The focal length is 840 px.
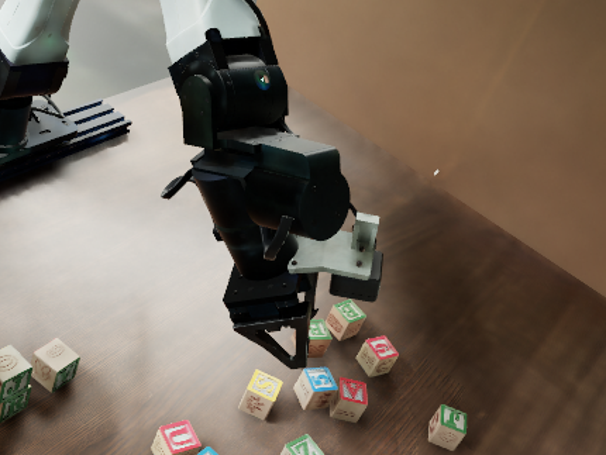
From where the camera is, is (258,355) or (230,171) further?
(258,355)

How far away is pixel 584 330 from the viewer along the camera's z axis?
1.14 meters

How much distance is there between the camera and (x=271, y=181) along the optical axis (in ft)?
2.05

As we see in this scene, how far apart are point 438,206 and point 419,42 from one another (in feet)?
0.81

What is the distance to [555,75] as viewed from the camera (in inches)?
45.70

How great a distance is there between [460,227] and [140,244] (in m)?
0.50

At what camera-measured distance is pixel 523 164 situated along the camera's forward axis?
1229mm

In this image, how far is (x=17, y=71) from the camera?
841mm

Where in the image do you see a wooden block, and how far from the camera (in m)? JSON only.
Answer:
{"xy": [3, 382], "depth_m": 0.689}

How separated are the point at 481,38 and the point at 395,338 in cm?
47.6

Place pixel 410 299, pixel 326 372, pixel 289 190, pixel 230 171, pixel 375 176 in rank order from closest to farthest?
pixel 289 190 < pixel 230 171 < pixel 326 372 < pixel 410 299 < pixel 375 176

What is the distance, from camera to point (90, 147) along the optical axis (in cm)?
106.9

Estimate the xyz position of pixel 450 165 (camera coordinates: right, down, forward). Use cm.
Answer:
(22.7, -9.6, 128.9)

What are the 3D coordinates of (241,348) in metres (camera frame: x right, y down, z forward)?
(-0.065, 0.128, 0.894)

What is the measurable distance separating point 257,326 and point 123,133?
49.3cm

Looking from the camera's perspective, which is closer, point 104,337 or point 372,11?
point 104,337

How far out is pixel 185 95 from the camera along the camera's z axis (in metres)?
0.65

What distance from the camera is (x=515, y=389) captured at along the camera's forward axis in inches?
39.29
